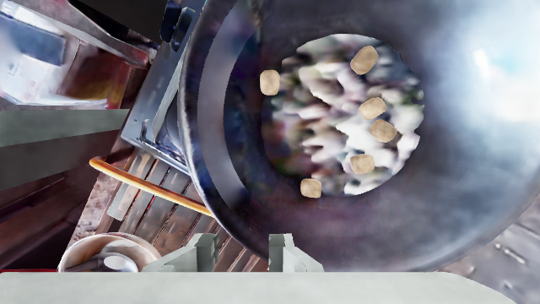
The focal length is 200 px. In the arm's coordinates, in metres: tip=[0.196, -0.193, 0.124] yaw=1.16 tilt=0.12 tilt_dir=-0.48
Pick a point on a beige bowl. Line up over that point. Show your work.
Beige bowl: at (95, 247)
Going straight down, the gripper lands at: (253, 198)
Gap right in the image ~ -0.318 m
Gap up in the image ~ -0.171 m
Image right, in the arm's axes = (cos(yaw), sin(yaw)) = (cos(1.16), sin(1.16)) = (0.399, 0.917)
Image up, in the arm's axes = (-sin(yaw), cos(yaw)) = (-0.917, 0.399)
Move = gap right * image right + gap up * image up = -0.318 * (0.399, 0.917) + (-0.171) * (-0.917, 0.399) = (0.030, -0.360) m
Target = tip + move = (0.196, -0.193) + (0.030, -0.360) = (0.226, -0.553) m
Length of the move = sqrt(0.030**2 + (-0.360)**2) = 0.361 m
Lined up to begin with (within 0.02 m)? 0.361 >= 0.02, so no
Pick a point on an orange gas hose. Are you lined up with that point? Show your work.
Orange gas hose: at (181, 200)
Going straight down, the gripper lands at: (253, 198)
Gap right in the image ~ -0.136 m
Gap up in the image ~ -0.067 m
Image right, in the arm's axes = (cos(yaw), sin(yaw)) = (cos(1.16), sin(1.16)) = (0.399, 0.917)
Image up, in the arm's axes = (-sin(yaw), cos(yaw)) = (-0.917, 0.399)
Move = gap right * image right + gap up * image up = -0.136 * (0.399, 0.917) + (-0.067) * (-0.917, 0.399) = (0.007, -0.151) m
Target = tip + move = (0.196, -0.193) + (0.007, -0.151) = (0.203, -0.344) m
Length of the move = sqrt(0.007**2 + (-0.151)**2) = 0.151 m
Lined up (within 0.02 m)? 0.151 >= 0.02, so no
